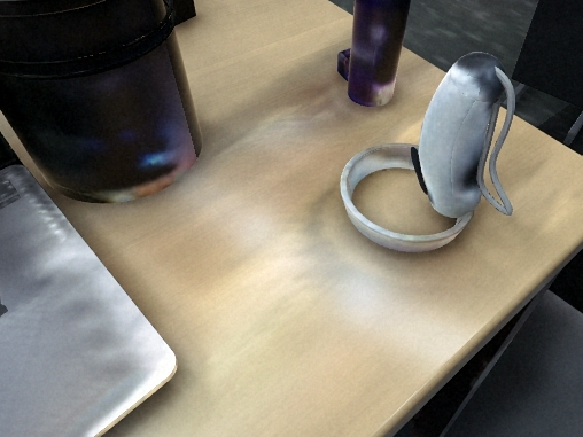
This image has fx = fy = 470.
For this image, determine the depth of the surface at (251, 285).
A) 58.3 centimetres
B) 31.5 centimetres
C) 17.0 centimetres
B
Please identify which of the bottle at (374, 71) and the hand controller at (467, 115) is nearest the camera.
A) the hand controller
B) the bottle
A
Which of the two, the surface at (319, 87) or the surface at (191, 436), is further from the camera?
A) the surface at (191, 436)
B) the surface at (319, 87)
B
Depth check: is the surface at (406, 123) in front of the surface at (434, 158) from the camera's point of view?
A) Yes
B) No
B
